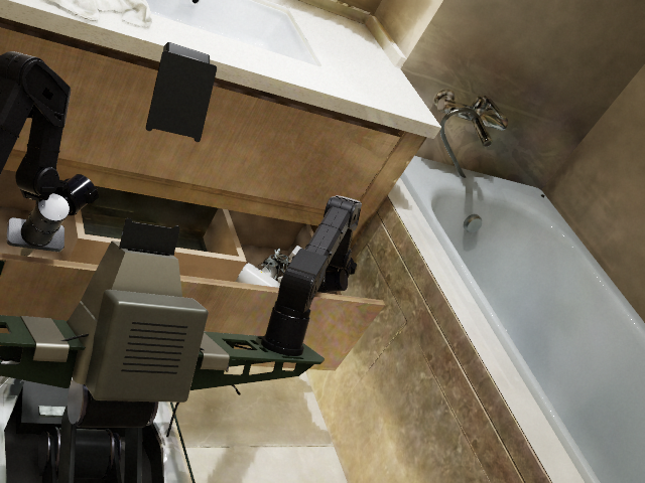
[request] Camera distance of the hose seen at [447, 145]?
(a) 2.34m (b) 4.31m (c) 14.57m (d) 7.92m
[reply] a
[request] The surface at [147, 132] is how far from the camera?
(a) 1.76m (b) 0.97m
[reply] a
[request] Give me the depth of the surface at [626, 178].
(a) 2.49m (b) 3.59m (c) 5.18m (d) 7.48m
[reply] a
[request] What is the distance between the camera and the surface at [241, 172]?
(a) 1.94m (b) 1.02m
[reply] a
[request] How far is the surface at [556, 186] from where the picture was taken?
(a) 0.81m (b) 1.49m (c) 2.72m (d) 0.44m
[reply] c
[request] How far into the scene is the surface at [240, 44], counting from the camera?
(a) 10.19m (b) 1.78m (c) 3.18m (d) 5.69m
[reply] b
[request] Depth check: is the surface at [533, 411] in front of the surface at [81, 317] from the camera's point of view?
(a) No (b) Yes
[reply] a
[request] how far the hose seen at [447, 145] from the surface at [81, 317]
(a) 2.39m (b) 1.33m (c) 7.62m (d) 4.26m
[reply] b
